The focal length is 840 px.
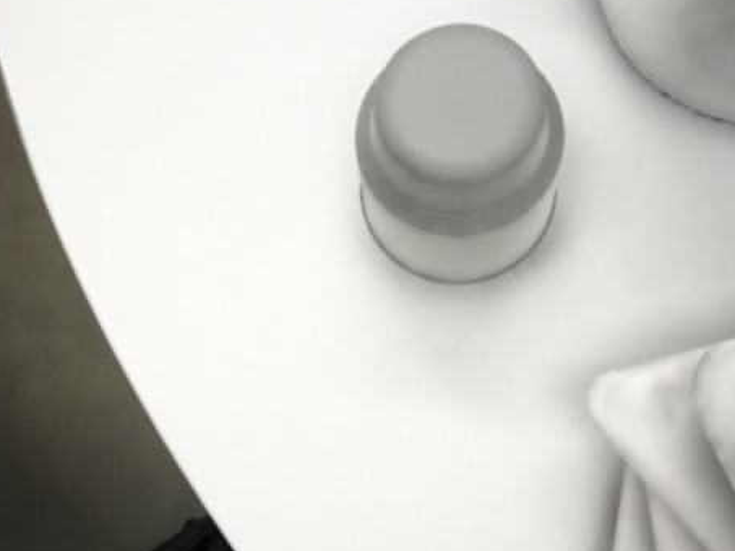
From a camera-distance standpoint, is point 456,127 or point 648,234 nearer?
point 456,127

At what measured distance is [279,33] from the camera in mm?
217

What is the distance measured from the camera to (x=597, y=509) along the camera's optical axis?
196 mm

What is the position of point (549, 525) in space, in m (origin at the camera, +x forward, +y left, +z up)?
(0.197, -0.041, -0.057)

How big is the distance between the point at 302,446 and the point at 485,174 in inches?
3.75

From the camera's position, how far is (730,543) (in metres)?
0.149

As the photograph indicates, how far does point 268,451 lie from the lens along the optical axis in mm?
205

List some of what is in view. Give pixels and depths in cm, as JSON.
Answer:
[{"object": "small shaker", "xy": [453, 240], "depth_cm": 16.0}]

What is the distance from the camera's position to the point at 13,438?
37.35 inches

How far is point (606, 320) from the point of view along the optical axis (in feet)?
0.658

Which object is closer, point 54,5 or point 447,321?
point 447,321

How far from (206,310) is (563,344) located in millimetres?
87

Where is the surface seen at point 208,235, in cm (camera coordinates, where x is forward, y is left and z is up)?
(21.3, 4.1, 1.0)

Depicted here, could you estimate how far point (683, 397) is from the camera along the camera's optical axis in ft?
0.513

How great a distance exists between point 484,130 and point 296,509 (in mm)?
110

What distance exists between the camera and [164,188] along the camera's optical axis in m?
0.215

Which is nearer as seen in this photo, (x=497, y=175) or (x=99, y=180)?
(x=497, y=175)

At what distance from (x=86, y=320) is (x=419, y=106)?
88.8 centimetres
